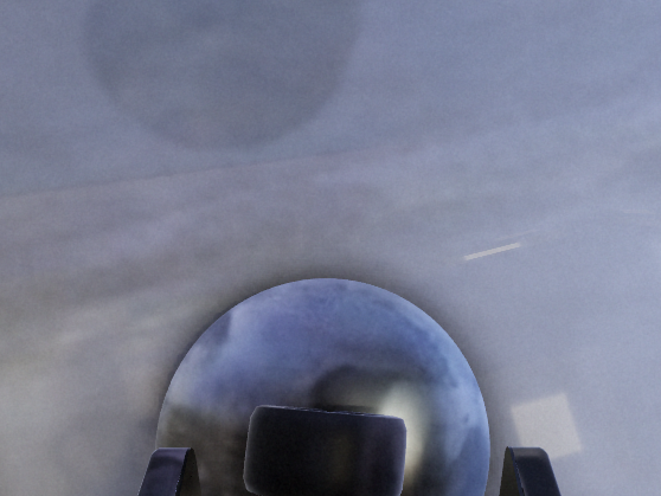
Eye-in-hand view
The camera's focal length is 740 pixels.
Depth check: which is nearer the camera, the point at (x=405, y=282) or the point at (x=37, y=188)? Answer: the point at (x=37, y=188)
How much is the distance from the point at (x=633, y=365) to the point at (x=10, y=366), in inches? A rough figure will do. Answer: 6 inches
What is the distance between the camera and the point at (x=10, y=366), in inches? A rough figure will do. Answer: 7 inches
How far away does the point at (x=633, y=365) sit from the point where this was shot, in inches? A rough figure will do. Answer: 7 inches
